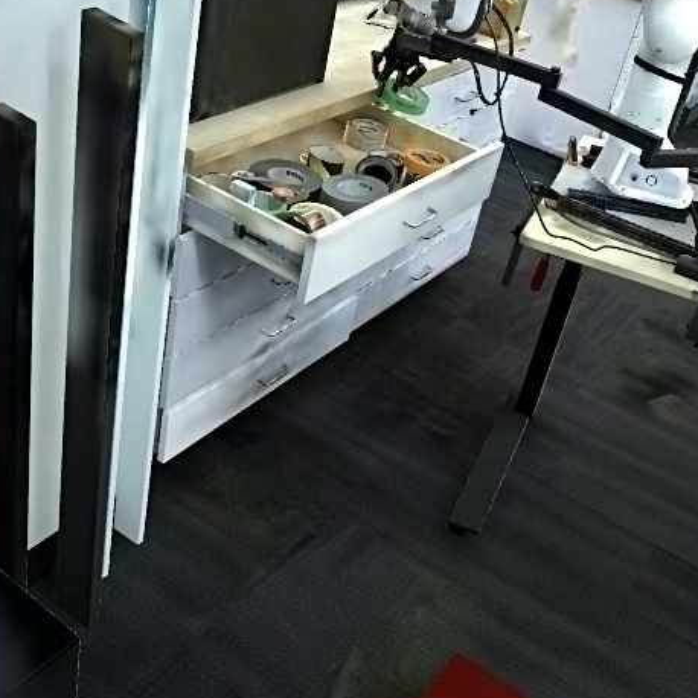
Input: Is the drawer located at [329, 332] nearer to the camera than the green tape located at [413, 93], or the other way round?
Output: green tape
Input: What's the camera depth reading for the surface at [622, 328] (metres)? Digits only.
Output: 3.43
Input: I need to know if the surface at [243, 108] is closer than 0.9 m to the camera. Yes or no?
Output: no
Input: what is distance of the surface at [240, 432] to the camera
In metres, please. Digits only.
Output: 2.59
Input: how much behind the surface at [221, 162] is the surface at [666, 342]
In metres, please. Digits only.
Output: 1.21
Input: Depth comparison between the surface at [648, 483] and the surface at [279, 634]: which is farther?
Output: surface at [648, 483]
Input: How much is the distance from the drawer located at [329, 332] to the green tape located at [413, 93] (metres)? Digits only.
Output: 0.70
